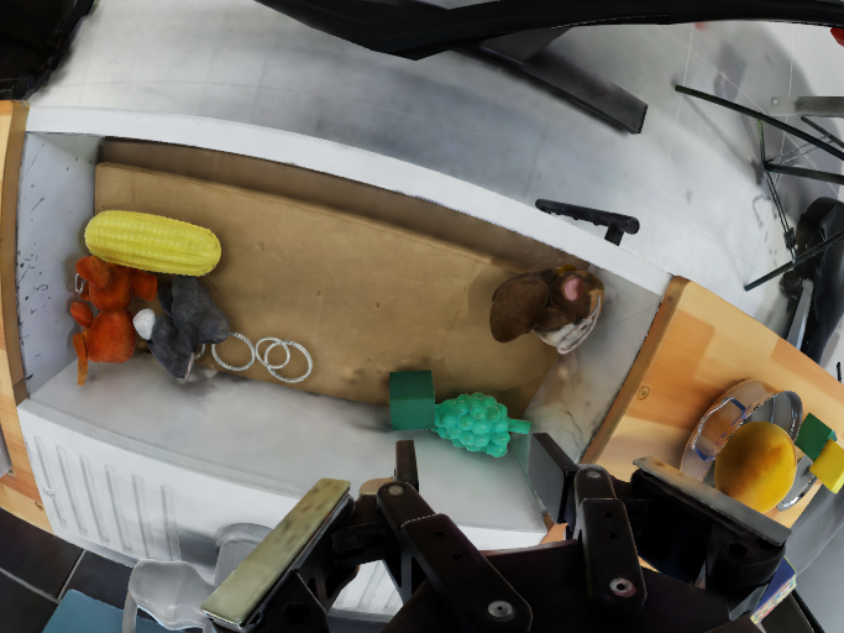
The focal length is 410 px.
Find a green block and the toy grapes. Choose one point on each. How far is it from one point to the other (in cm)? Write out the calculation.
Green block: pixel (414, 392), depth ≈ 26.0 cm
Toy grapes: pixel (480, 427), depth ≈ 26.0 cm
Difference across the image ≈ 4.9 cm
Depth difference = 26.0 - 26.0 = 0.0 cm
Straight-line distance = √(difference across the image² + depth difference²) = √(4.9² + 0.0²) = 4.9 cm
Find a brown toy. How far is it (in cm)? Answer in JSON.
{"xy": [538, 302], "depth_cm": 20.6}
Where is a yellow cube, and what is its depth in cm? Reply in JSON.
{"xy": [828, 463], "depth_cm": 17.8}
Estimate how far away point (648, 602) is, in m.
0.062
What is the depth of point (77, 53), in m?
0.468
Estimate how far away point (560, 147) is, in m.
0.642
